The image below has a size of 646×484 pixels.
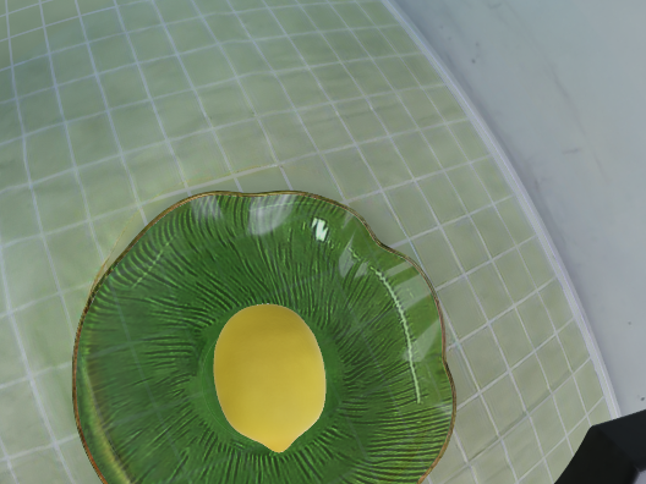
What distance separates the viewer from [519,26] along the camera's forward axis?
1.080 ft

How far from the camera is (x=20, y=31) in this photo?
296 millimetres

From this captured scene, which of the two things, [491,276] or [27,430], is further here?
[491,276]

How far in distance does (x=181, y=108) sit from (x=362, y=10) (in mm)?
240

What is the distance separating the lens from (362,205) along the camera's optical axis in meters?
0.331

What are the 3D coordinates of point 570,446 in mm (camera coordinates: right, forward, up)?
(231, 317, -182)

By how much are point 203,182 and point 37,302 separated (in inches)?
5.69

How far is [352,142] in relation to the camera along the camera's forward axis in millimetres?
350

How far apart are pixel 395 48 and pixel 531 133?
16.2 centimetres

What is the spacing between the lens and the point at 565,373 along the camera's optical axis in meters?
0.340

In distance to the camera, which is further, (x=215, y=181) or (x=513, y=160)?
(x=513, y=160)

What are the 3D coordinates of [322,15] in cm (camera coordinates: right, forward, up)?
(0.4, 40.0, 23.3)

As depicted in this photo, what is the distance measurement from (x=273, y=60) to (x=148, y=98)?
0.117 metres

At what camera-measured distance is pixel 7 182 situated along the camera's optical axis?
0.828 feet

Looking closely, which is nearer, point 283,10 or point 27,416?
point 27,416

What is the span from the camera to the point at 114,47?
0.318 metres

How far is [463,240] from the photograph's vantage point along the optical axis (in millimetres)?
350

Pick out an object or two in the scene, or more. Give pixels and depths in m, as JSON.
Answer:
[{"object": "yellow lemon", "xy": [251, 384], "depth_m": 0.202}]
